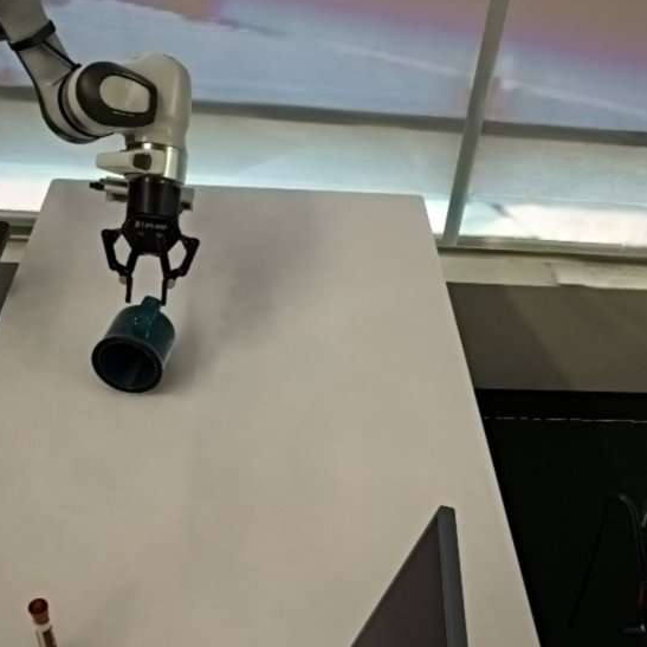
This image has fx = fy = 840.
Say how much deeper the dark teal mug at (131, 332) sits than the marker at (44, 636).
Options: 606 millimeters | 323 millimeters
323 millimeters
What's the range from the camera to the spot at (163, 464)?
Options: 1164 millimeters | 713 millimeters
1164 millimeters
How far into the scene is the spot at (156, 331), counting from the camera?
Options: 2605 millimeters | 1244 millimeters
1244 millimeters
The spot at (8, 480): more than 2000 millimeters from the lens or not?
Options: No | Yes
No
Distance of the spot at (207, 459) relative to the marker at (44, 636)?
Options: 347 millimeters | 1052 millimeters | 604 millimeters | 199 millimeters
347 millimeters
